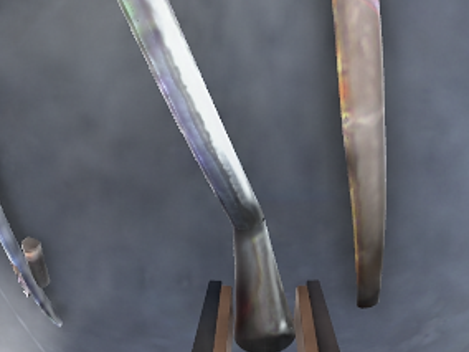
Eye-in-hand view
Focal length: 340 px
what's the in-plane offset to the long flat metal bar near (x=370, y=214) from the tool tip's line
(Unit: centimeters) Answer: Approximately 3.9 cm to the right and 1.4 cm up.
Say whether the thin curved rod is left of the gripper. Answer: yes
